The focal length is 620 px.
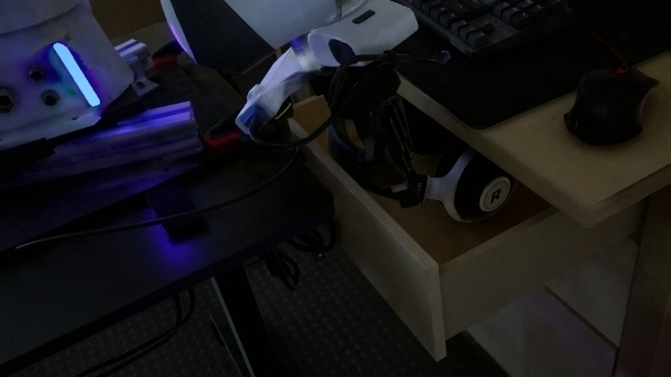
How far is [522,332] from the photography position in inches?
41.71

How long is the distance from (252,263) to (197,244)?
1.028 metres

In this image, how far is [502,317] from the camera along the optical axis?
1102mm

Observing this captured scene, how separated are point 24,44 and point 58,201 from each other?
16.3 centimetres

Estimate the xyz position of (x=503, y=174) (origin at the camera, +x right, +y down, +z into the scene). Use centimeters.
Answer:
(18.5, -1.6, 68.6)

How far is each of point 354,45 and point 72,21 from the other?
0.326m

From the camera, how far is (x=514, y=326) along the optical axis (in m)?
1.078

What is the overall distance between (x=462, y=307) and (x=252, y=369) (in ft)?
1.838

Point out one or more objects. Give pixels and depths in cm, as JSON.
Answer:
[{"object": "mouse cable", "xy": [615, 51], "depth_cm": 66.9}]

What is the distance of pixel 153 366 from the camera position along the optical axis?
4.642 feet

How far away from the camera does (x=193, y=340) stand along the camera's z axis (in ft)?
4.764

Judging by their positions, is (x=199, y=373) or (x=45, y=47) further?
(x=199, y=373)

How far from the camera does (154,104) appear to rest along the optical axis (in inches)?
31.34

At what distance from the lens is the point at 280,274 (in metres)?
0.738

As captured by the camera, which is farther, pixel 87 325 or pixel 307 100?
pixel 307 100

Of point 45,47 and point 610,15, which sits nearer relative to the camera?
point 45,47

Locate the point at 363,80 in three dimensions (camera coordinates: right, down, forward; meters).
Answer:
(0.023, -0.087, 0.504)

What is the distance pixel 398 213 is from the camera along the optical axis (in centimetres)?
77.3
